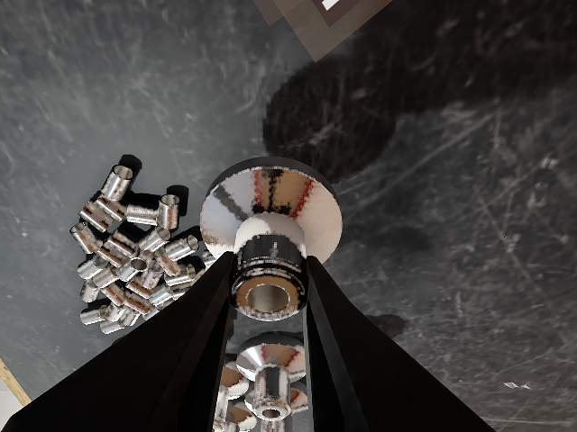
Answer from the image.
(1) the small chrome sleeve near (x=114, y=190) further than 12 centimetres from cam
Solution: yes
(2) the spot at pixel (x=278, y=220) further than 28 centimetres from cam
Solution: no
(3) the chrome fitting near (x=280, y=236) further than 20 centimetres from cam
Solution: no
